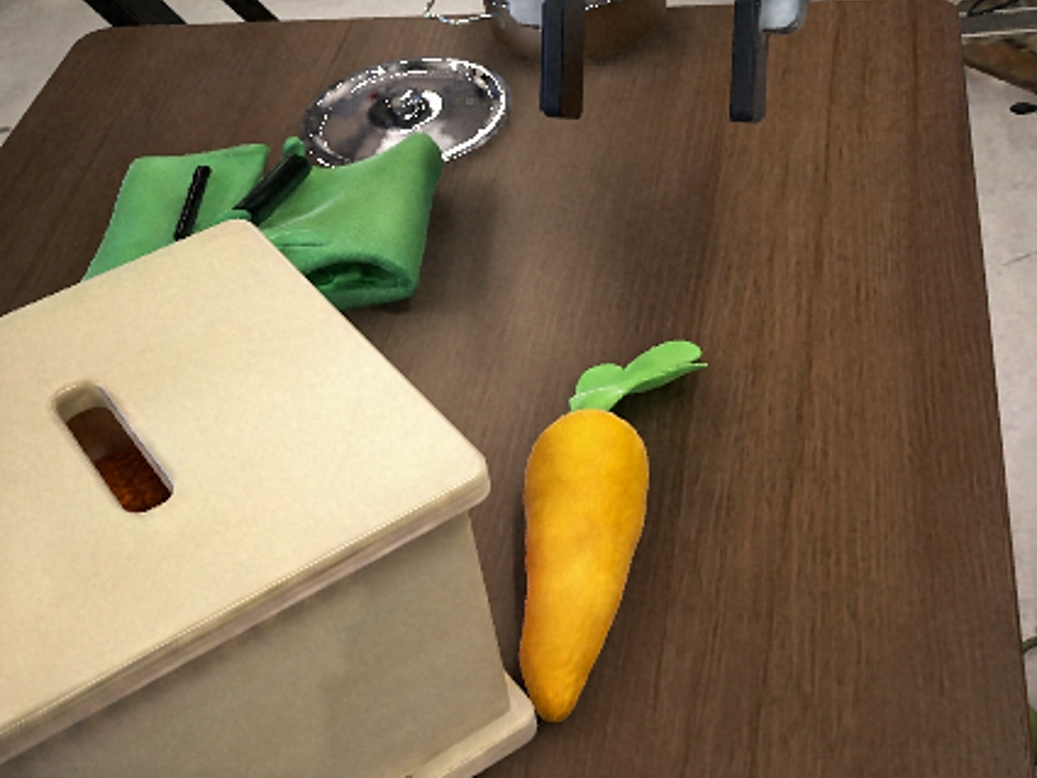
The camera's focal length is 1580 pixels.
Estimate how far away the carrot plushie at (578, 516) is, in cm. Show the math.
Real span ≈ 4.0 cm
Endpoints: (522, 496), (638, 539)
Apparent span = √((638 − 522)² + (539 − 496)²) = 124 px
Depth = focal length × real span / apparent span = 1580 × 4.0 / 124 = 51.0 cm
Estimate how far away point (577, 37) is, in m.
0.500
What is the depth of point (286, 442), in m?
0.408
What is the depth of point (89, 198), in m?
0.710
